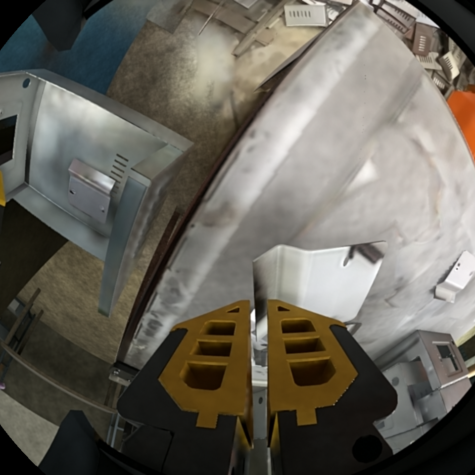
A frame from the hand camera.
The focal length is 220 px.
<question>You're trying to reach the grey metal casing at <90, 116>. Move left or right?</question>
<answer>Going by the photo, left.</answer>
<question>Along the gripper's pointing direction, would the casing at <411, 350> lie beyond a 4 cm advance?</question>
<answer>Yes.</answer>
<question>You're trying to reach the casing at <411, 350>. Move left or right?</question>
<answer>I'm going with right.</answer>
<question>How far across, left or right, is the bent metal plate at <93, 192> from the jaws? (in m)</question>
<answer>Close to 0.176 m left.</answer>
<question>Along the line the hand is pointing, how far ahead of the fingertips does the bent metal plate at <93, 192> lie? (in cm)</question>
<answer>Roughly 11.7 cm ahead of the tips.</answer>
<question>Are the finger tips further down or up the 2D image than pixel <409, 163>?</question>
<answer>In the 2D image, the finger tips appear further down.</answer>
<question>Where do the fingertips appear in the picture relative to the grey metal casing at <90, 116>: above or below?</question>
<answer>The fingertips appear below the grey metal casing at <90, 116> in the picture.</answer>
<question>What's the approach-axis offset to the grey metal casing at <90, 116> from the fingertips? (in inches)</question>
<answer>The grey metal casing at <90, 116> is 4.4 in ahead.</answer>
